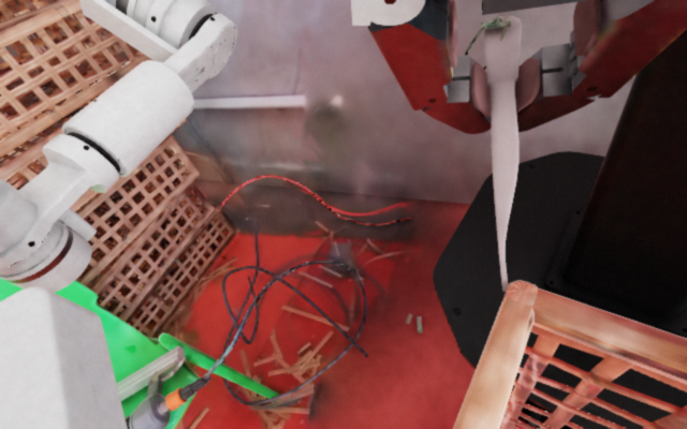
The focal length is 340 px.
The surface at (419, 119) closer than the surface at (149, 373)? nope
Estimate how far from the lens the surface at (557, 31) is. approximately 625 mm
how far is the surface at (149, 373) from the surface at (661, 61) in real life approximately 796 mm
Which one is more distant from the lens: the surface at (183, 426) or the surface at (163, 26)? the surface at (183, 426)
What depth does the camera see the surface at (661, 61) at? approximately 280 mm
Roughly how far is the surface at (557, 31) from the surface at (419, 119) in the actual scene? approximately 332 mm
Check whether the distance from the camera to the surface at (682, 283) is below 1000 mm. yep
